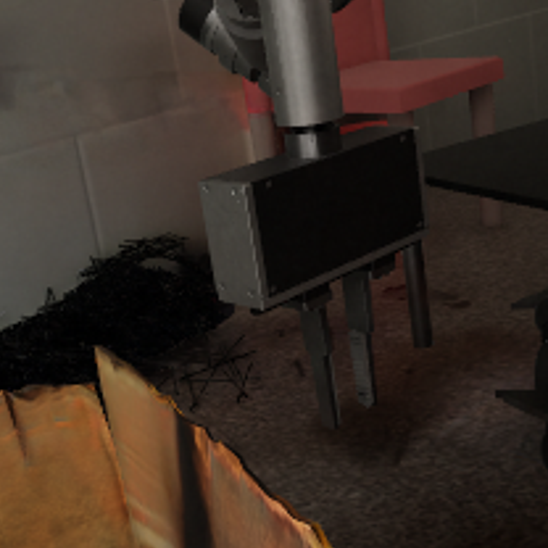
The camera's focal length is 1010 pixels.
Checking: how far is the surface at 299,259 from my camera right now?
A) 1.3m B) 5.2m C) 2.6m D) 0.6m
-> D
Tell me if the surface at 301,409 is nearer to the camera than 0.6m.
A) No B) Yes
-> A
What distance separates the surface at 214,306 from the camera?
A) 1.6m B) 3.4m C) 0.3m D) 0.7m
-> A
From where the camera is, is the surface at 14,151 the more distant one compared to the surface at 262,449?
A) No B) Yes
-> B
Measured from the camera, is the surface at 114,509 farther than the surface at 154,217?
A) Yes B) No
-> B
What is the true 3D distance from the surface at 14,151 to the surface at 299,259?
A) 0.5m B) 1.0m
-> B
